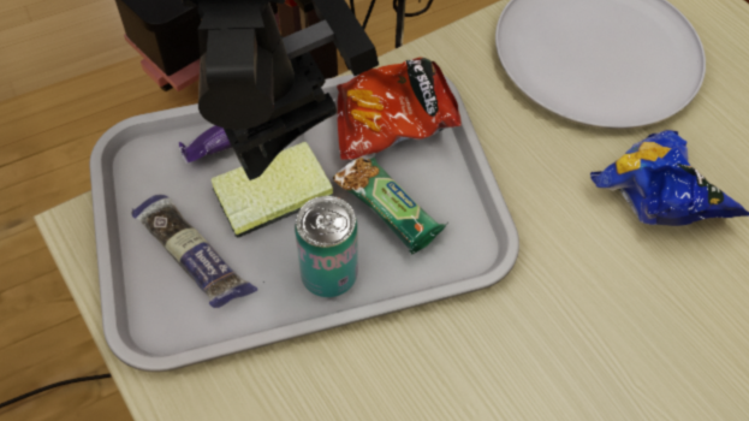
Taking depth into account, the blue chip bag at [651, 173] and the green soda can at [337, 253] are 35.3 centimeters apart.
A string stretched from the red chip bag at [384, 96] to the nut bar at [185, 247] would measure 26.2 centimeters.
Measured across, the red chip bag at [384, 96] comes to 9.0 centimeters.
